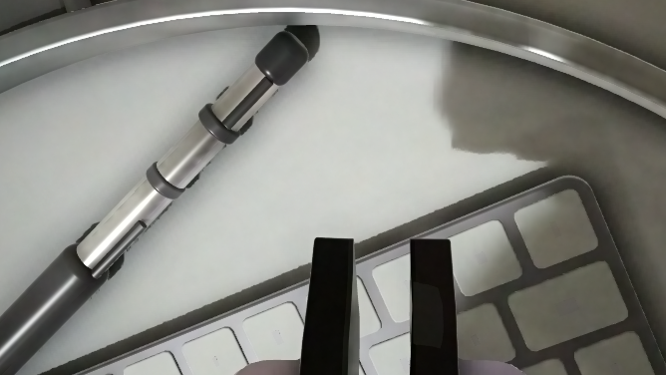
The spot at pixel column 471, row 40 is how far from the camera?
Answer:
178 mm
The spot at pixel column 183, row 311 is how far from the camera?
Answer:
219 mm
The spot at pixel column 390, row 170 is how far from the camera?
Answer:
199 mm
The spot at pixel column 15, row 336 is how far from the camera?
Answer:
219 mm
